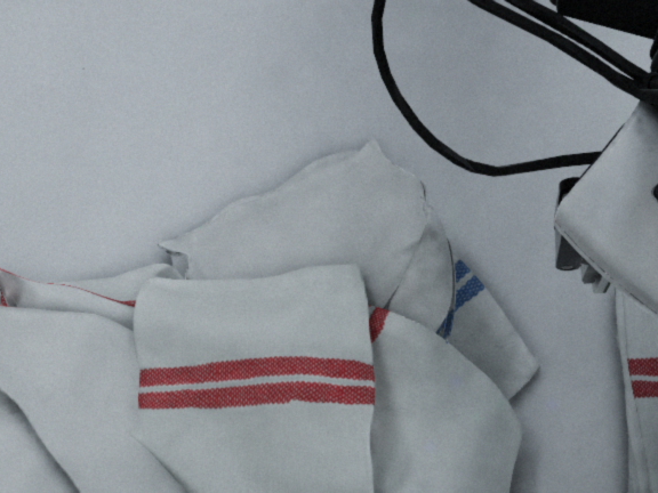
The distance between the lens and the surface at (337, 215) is 61 centimeters.
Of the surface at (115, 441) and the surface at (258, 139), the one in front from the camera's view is the surface at (115, 441).
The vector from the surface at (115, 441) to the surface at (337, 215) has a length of 19 centimeters.
